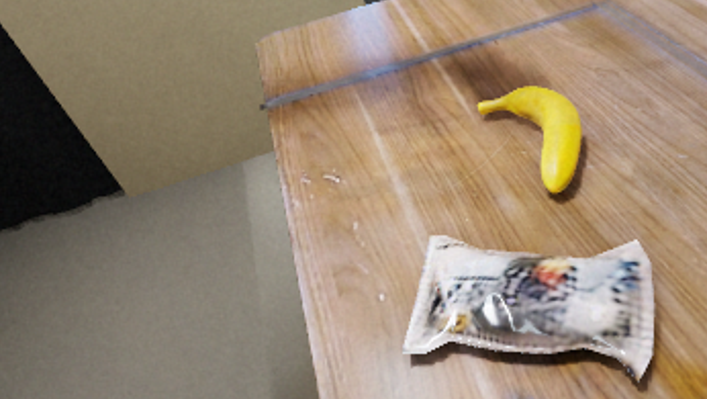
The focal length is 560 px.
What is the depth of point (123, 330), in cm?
167.4
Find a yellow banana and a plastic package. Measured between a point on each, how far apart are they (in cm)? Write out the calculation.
Yellow banana: at (550, 105), depth ≈ 53.3 cm
Plastic package: at (481, 305), depth ≈ 39.6 cm
Difference across the image ≈ 19.3 cm
Depth difference = 53.3 − 39.6 = 13.7 cm
Distance = √(difference across the image² + depth difference²) = √(19.3² + 13.7²) = 23.7 cm
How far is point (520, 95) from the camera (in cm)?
56.6
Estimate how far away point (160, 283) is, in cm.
179.2
